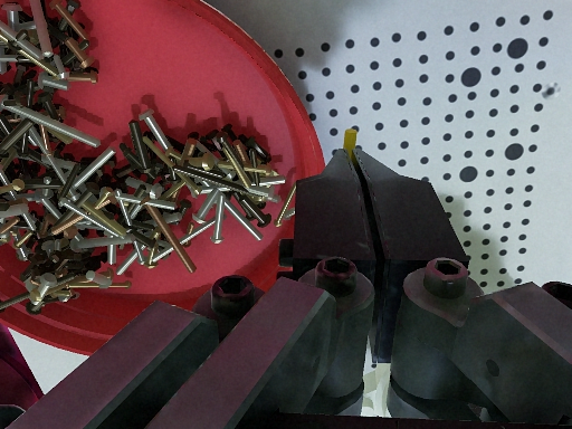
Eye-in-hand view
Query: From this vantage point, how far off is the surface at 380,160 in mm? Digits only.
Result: 175
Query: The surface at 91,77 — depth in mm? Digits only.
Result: 153
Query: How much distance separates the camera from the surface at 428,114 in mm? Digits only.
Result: 166
